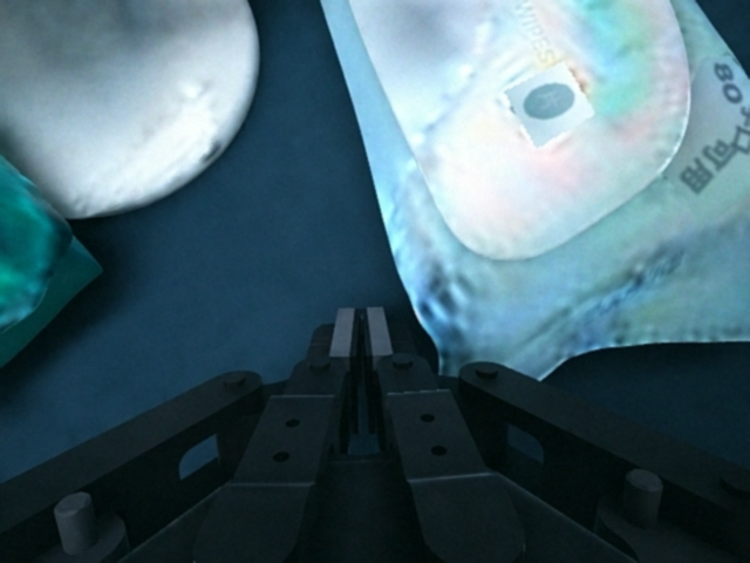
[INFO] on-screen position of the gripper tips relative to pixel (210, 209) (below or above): Below.
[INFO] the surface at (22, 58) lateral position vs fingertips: Left by 4.4 inches.
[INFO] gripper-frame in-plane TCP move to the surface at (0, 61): Left by 4.7 inches, up by 3.3 inches.
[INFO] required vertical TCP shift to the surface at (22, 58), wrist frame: Up by 3.4 inches.
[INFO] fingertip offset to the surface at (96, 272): Left by 4.1 inches, up by 0.3 inches, forward by 2.0 inches.
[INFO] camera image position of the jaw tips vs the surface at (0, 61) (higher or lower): Lower.
